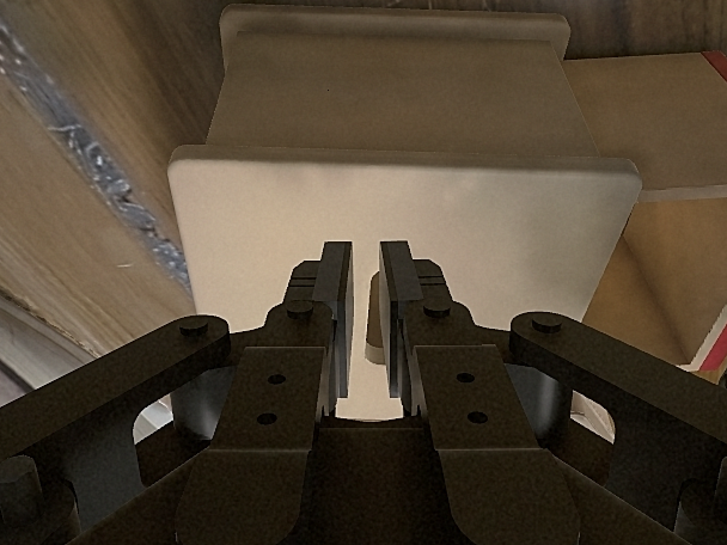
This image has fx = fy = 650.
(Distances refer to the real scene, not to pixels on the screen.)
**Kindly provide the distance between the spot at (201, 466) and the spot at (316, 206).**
approx. 148 millimetres

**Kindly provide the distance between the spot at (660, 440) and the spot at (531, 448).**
approx. 28 millimetres

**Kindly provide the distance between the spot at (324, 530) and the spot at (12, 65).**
approx. 300 millimetres

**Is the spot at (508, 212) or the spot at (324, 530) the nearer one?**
the spot at (324, 530)

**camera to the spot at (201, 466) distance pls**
approx. 69 millimetres

